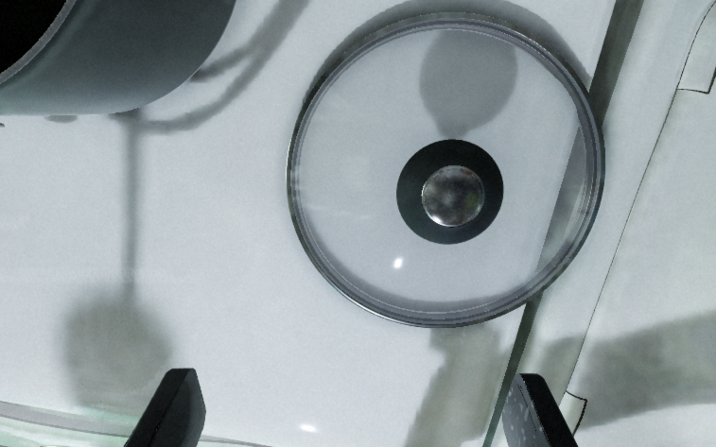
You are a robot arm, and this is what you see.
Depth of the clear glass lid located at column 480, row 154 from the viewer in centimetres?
The depth is 19.0 cm.
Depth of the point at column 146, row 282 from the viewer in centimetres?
The depth is 27.3 cm.
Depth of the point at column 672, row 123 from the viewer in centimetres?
The depth is 22.6 cm.
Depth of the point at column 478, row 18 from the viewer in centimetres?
The depth is 21.5 cm.
